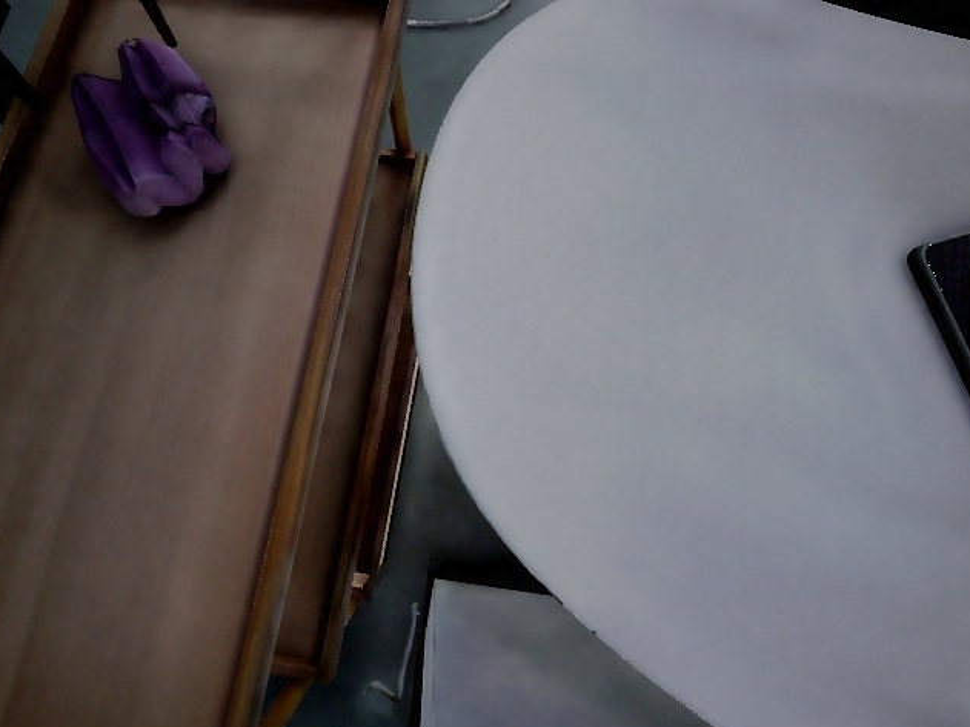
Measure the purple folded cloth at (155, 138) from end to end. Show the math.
Physical size ≈ 11.9 cm
Edges: (119, 65), (188, 203)
Size in pixels = √((188 - 119)² + (203 - 65)²) = 154 px
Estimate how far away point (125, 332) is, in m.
0.321
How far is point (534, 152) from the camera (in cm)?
25.7
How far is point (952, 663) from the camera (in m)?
0.216
